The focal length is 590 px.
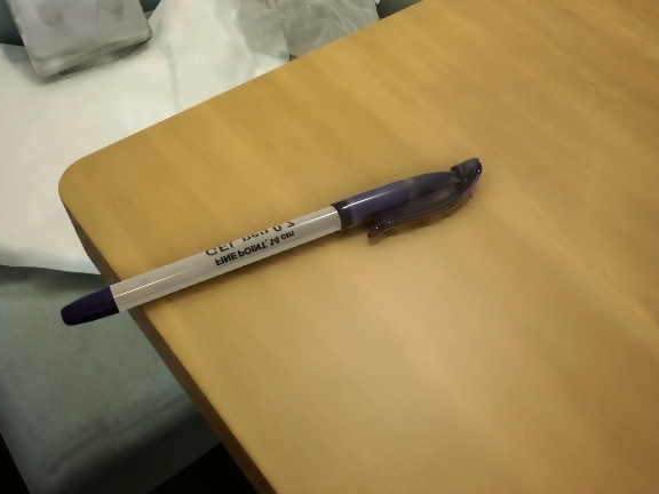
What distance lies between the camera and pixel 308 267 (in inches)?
7.34

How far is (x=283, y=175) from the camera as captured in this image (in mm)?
208

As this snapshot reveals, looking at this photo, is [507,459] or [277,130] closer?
[507,459]

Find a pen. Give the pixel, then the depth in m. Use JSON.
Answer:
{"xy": [96, 305], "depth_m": 0.165}

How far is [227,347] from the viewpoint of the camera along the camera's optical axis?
16.8 cm

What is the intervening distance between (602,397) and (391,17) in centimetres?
18.4

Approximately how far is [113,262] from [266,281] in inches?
1.89

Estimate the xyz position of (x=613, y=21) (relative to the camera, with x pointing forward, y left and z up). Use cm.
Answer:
(27.8, -13.4, 10.6)

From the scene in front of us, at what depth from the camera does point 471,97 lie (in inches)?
9.42

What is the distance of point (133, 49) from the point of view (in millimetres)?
642

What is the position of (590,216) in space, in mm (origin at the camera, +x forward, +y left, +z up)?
(207, -92, 11)

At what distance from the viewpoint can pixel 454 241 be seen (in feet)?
0.64

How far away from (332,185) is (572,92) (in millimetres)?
116

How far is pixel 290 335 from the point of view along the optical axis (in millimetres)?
172

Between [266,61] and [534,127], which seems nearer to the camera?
[534,127]

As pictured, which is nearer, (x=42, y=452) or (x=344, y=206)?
(x=344, y=206)

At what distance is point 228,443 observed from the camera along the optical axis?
0.17 meters

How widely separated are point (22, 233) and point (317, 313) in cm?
39.1
